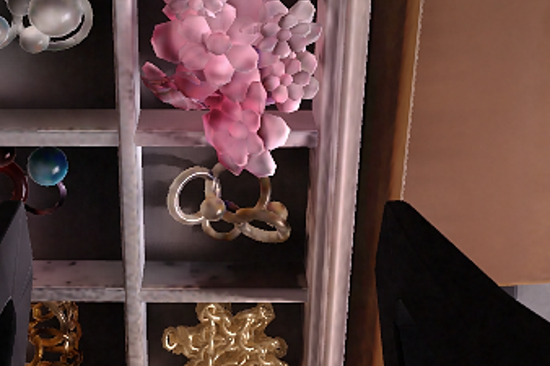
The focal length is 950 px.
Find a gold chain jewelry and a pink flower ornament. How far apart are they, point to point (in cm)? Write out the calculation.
Gold chain jewelry: pixel (210, 358), depth ≈ 27.7 cm
Pink flower ornament: pixel (238, 65), depth ≈ 22.4 cm
Offset across the image ≈ 7.8 cm
Depth offset = 27.7 − 22.4 = 5.3 cm
Total distance = √(offset across the image² + depth offset²) = √(7.8² + 5.3²) = 9.4 cm
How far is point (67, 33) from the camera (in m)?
0.237
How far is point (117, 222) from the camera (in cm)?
27.0
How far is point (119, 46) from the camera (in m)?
0.232
